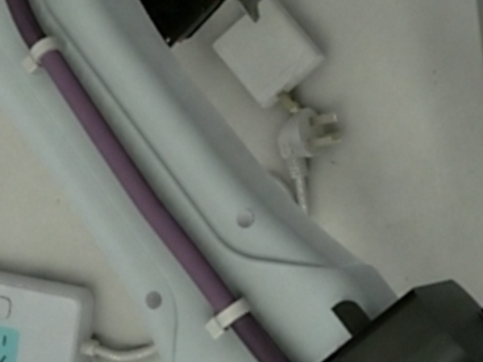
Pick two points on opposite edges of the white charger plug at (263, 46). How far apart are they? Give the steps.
Real size ≈ 6.0 cm
Endpoints: (239, 18), (295, 84)
Size in pixels = sqrt((295 - 239)^2 + (84 - 18)^2) = 87 px
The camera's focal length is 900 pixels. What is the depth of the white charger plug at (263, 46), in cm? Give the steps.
Distance = focal length * real size / size in pixels = 900 * 6.0 / 87 = 62.1 cm
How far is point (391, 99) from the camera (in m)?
0.625
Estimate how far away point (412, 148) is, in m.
0.622
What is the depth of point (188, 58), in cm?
65.7
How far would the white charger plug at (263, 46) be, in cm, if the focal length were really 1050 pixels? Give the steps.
Distance = focal length * real size / size in pixels = 1050 * 6.0 / 87 = 72.4 cm
